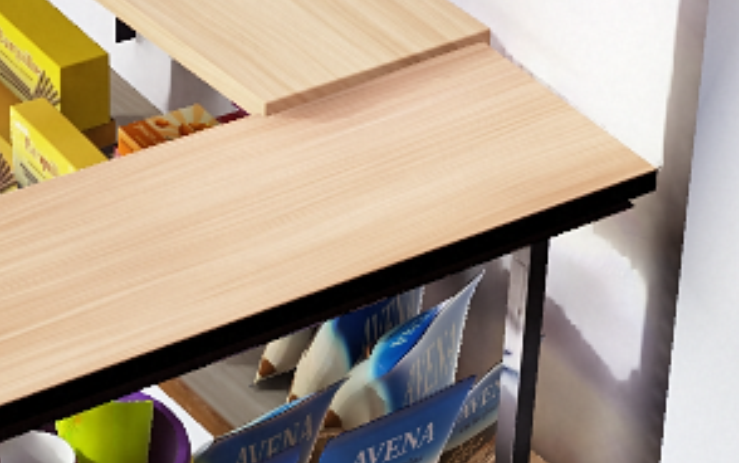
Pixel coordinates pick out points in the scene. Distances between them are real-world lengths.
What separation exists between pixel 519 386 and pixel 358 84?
1.024ft

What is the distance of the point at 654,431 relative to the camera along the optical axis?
3.212m

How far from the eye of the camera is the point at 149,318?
2.885 m

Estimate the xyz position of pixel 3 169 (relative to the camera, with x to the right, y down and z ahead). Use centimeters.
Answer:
(-38.0, -6.4, 368.0)

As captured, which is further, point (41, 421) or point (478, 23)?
point (478, 23)

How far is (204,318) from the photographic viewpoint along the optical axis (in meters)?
2.887

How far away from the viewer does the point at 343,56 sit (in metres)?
3.209

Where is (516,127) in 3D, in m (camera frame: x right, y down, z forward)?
(0.131, -0.093, 3.140)

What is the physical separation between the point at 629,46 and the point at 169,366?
521 mm

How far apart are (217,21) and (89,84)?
16.35 inches

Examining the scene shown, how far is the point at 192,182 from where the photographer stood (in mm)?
3051

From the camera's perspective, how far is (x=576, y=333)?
3.278 m

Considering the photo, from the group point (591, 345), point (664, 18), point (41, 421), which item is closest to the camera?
point (41, 421)

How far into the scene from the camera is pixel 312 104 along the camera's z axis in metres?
3.160

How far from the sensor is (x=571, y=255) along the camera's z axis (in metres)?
3.249

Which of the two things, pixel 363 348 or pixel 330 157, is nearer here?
pixel 330 157

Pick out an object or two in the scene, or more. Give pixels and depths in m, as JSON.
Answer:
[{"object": "yellow box", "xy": [28, 51], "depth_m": 3.669}]

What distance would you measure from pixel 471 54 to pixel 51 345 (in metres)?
0.583
